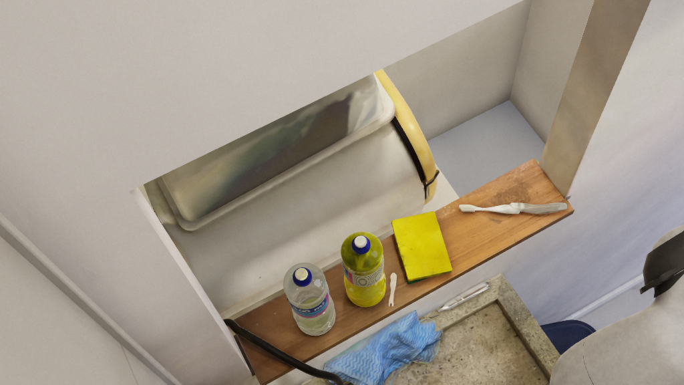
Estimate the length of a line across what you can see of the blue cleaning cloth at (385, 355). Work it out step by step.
Physical span: about 19.8 cm
Edge pixels: (344, 380), (434, 328)
Apparent span = sqrt((434 - 344)^2 + (380 - 328)^2) = 104 px
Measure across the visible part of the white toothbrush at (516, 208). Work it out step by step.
Physical span: about 18.0 cm
Edge pixels: (459, 208), (567, 208)
Apparent span = 567 - 459 = 108 px
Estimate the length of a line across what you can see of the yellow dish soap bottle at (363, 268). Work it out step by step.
Physical span: about 5.8 cm
Edge pixels: (344, 271), (383, 266)
Apparent span = sqrt((383 - 344)^2 + (271 - 266)^2) = 39 px
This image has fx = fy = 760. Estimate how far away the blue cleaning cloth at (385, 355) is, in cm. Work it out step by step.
Depth = focal length * physical span / apparent span = 760 * 19.8 / 104 = 144.7 cm
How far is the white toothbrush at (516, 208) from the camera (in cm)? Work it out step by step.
Depth = focal length * physical span / apparent span = 760 * 18.0 / 108 = 126.7 cm
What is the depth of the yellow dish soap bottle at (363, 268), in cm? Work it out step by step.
Depth = focal length * physical span / apparent span = 760 * 5.8 / 39 = 113.0 cm
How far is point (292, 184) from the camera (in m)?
1.23
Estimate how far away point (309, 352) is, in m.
1.21
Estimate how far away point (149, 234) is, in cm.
72.3
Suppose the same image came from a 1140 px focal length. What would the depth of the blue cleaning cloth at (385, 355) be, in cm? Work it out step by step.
Depth = focal length * physical span / apparent span = 1140 * 19.8 / 104 = 217.0 cm
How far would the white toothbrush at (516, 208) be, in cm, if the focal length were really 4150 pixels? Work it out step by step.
Depth = focal length * physical span / apparent span = 4150 * 18.0 / 108 = 691.7 cm
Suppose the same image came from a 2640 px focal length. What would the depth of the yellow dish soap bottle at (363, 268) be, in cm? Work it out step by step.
Depth = focal length * physical span / apparent span = 2640 * 5.8 / 39 = 392.6 cm
